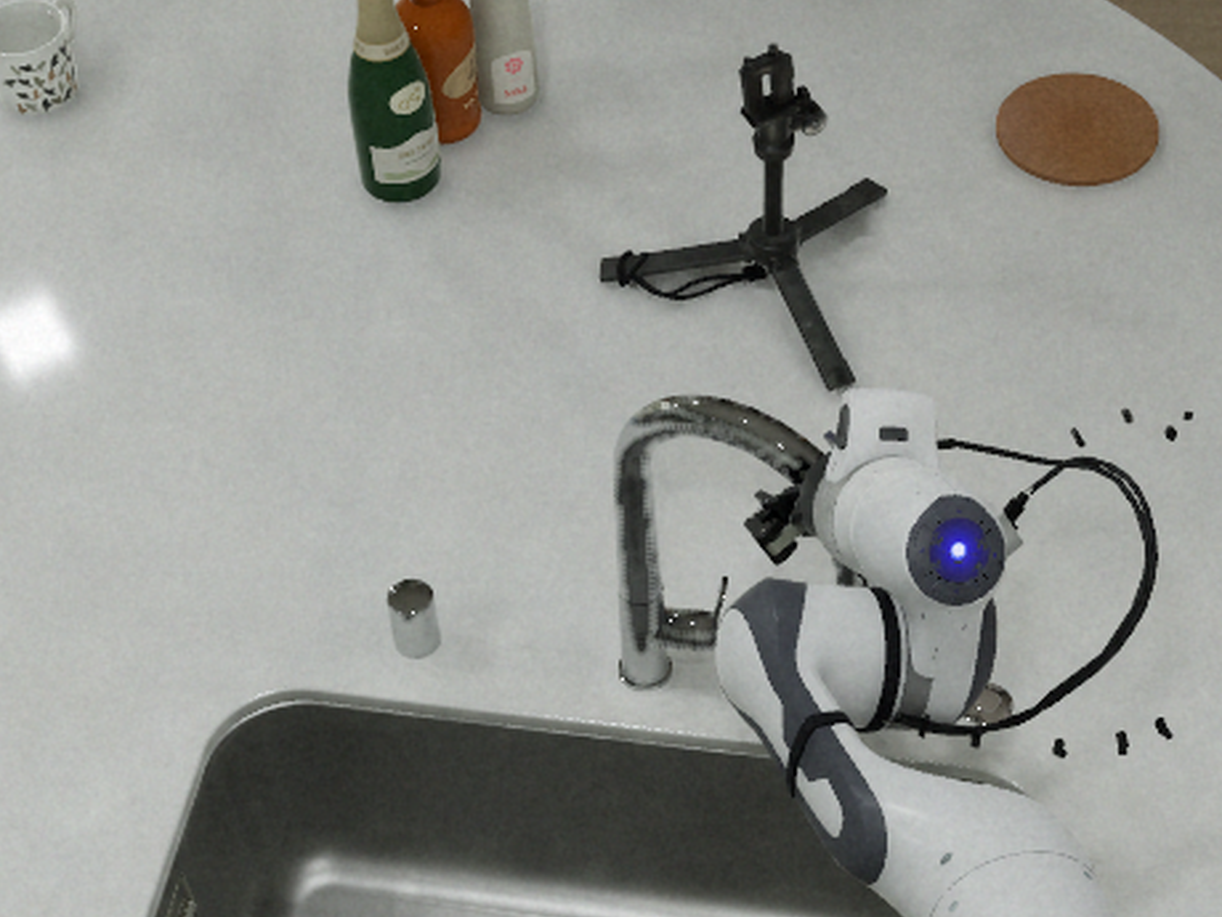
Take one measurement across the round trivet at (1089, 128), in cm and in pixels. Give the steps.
Real size ≈ 17.1 cm
Edge pixels: (996, 128), (1158, 128)
Size in the image = 1158 − 996 = 162 px
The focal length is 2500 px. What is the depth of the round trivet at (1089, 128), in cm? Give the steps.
Distance = focal length × real size ÷ size in the image = 2500 × 17.1 ÷ 162 = 263.9 cm
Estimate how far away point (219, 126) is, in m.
2.75
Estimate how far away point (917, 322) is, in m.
2.51
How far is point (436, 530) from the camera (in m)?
2.37
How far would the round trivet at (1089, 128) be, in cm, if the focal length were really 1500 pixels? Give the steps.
Distance = focal length × real size ÷ size in the image = 1500 × 17.1 ÷ 162 = 158.3 cm
